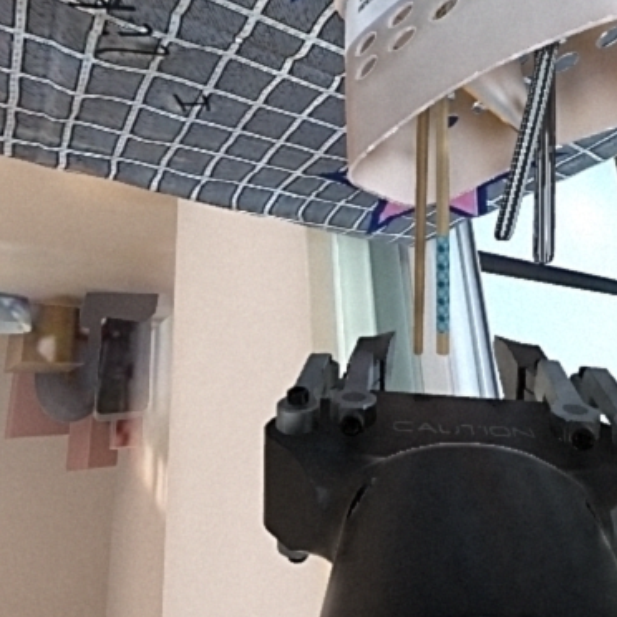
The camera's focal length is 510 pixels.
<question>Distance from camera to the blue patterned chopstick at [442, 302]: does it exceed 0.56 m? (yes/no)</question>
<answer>No.</answer>
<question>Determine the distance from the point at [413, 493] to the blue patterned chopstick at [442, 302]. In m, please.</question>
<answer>Approx. 0.248 m.</answer>
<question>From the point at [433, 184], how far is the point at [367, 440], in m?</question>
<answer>Approx. 0.220 m.</answer>
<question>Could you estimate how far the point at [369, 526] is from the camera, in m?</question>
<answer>Approx. 0.081 m.</answer>
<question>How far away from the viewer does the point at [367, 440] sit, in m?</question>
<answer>Approx. 0.117 m.</answer>
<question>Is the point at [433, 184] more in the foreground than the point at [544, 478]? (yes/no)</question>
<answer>No.</answer>
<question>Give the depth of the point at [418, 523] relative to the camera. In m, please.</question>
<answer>Approx. 0.073 m.</answer>
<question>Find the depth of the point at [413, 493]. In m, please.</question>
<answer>Approx. 0.081 m.</answer>
